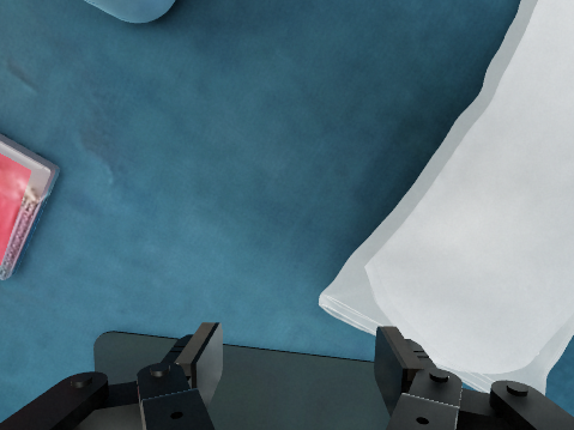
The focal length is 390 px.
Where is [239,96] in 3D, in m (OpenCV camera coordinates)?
(-0.029, -0.072, 0.255)

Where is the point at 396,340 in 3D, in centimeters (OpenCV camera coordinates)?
(3.7, 4.3, 12.9)

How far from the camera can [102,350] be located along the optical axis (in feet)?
0.977

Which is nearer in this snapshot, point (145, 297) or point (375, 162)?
point (375, 162)

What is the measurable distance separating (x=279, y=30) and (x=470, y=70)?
0.117 m

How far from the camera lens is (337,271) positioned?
0.279 meters

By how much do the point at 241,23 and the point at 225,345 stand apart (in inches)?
8.57

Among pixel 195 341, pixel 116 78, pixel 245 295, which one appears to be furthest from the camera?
pixel 245 295

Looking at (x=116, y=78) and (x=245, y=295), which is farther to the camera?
(x=245, y=295)

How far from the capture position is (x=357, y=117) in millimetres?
255

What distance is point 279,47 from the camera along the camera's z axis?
248 millimetres

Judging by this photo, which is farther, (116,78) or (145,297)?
(145,297)

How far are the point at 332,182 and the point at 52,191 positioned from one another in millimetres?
189

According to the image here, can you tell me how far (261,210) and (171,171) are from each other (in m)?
0.064

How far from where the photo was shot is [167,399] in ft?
0.269

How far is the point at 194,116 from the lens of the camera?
25.8 centimetres

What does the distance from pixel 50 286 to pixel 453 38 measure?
31.7 centimetres

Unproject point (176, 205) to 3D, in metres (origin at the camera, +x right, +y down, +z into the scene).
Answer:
(-0.075, -0.005, 0.272)

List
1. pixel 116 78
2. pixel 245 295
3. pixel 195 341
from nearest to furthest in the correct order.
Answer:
1. pixel 195 341
2. pixel 116 78
3. pixel 245 295

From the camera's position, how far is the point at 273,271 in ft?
0.922

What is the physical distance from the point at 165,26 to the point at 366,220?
0.560 feet

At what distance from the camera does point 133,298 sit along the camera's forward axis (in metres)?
0.289

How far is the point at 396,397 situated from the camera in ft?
0.377
